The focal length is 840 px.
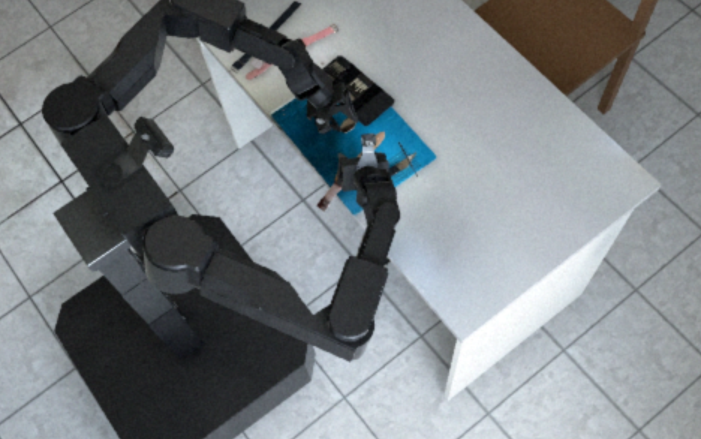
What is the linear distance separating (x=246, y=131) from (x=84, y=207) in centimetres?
123.0

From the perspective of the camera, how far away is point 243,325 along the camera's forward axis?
8.098 ft

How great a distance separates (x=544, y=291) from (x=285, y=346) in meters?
0.756

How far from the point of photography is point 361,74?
7.001 feet

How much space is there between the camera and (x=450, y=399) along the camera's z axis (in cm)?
259.9

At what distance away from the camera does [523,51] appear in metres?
2.561

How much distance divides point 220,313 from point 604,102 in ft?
4.898

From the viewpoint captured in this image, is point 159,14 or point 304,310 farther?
point 159,14

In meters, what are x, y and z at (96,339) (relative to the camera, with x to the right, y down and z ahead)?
(-0.758, 0.358, 2.475)

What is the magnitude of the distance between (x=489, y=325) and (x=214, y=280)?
2.500 feet

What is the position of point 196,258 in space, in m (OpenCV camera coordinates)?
(-0.291, 0.074, 1.578)

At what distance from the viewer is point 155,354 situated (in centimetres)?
244.7

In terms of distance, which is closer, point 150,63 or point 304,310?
point 304,310

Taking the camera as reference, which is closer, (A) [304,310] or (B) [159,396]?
(A) [304,310]

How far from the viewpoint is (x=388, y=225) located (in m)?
1.691

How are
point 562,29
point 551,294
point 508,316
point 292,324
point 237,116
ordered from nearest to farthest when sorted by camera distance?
point 292,324 < point 508,316 < point 551,294 < point 562,29 < point 237,116

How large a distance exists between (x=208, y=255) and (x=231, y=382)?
906 mm

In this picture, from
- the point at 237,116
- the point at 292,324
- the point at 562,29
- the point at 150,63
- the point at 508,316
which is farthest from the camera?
the point at 237,116

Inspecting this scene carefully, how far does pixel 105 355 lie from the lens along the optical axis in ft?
8.048

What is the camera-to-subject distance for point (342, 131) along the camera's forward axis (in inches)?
79.53

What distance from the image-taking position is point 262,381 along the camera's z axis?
2399mm

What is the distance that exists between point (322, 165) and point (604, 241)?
0.768 metres

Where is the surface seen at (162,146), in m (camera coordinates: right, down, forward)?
(-0.365, -0.143, 1.616)
